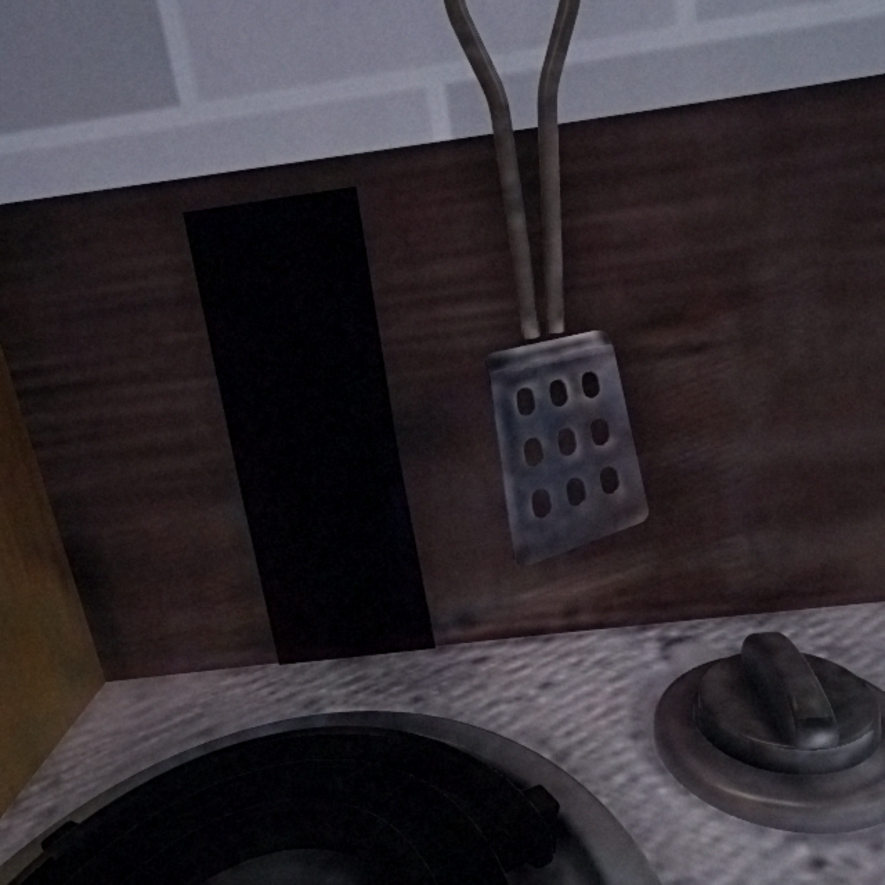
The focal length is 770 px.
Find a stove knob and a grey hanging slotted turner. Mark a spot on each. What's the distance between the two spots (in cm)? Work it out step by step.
Stove knob: pixel (795, 721), depth ≈ 14.9 cm
Grey hanging slotted turner: pixel (585, 459), depth ≈ 15.3 cm
Offset across the image ≈ 6.5 cm
Depth offset = 15.3 - 14.9 = 0.4 cm
Total distance = sqrt(offset across the image^2 + depth offset^2) = sqrt(6.5^2 + 0.4^2) = 6.5 cm
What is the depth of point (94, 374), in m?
0.202
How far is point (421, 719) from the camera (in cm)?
17.2
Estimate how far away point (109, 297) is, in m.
0.196
